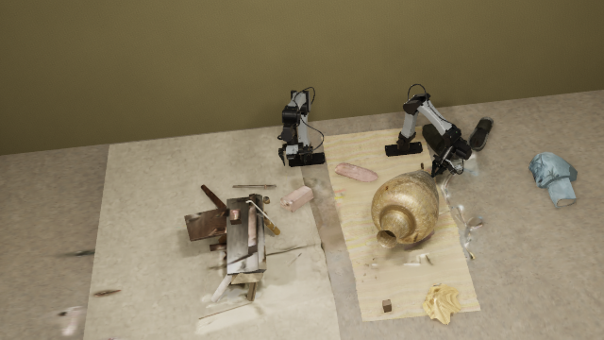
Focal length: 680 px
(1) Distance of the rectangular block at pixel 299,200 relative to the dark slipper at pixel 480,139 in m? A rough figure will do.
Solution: 1.0 metres.
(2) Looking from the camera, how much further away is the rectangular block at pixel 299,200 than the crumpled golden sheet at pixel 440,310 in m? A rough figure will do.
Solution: 0.5 metres.
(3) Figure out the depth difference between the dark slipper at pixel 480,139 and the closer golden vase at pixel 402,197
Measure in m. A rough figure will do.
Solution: 0.6 metres.
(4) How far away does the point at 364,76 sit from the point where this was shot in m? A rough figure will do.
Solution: 3.7 metres.
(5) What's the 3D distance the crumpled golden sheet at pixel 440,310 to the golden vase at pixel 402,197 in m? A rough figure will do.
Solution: 0.5 metres.
